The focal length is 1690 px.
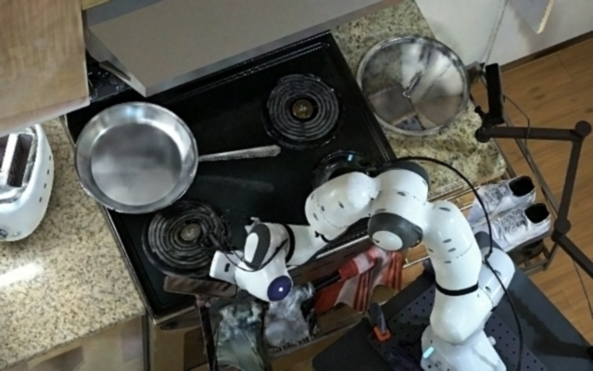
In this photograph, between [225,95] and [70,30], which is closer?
[70,30]

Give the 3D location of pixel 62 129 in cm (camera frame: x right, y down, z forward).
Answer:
(-61.8, -14.8, 447.3)

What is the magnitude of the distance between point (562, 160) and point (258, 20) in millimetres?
2125

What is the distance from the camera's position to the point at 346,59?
15.155ft

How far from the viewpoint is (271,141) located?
4440mm

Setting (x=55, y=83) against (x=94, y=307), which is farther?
(x=94, y=307)

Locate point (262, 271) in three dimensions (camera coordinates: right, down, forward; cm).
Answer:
(-7.9, 20.0, 394.7)

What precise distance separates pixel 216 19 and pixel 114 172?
85.7 centimetres

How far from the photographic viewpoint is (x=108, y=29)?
3.554 metres

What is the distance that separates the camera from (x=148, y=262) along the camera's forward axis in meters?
4.275

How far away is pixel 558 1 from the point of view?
5.331 meters

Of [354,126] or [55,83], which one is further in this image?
[354,126]

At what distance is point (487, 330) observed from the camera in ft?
14.056

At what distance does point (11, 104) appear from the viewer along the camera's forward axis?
3693 mm

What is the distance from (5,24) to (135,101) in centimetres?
105.8

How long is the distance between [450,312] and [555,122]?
6.169 feet

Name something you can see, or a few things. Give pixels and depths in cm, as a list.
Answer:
- silver pan lid [413,91]: 457.4 cm
- drip pan [354,159]: 445.1 cm
- burner [191,230]: 426.2 cm

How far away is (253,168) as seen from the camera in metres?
4.405
